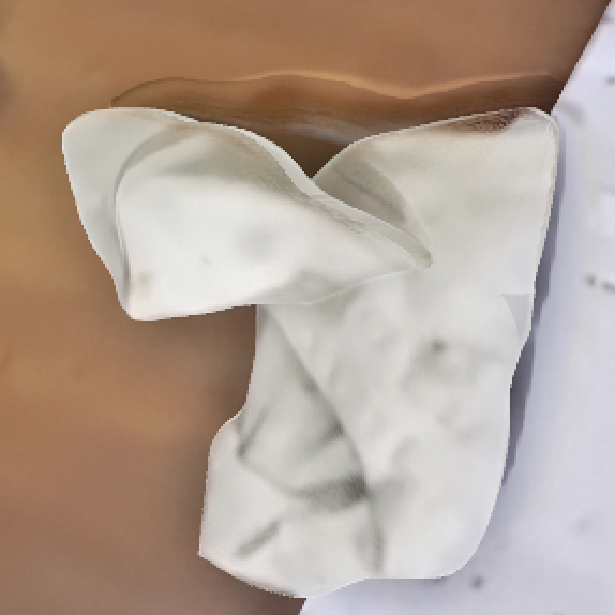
viewer distance to the crumpled off-white cloth at (380, 350): 19.0 cm.
viewer distance to the spot at (577, 155): 22.4 cm.
viewer distance to the spot at (399, 506): 18.6 cm.
viewer distance to the spot at (564, 101): 22.9 cm.
viewer distance to the spot at (433, 504): 18.5 cm.
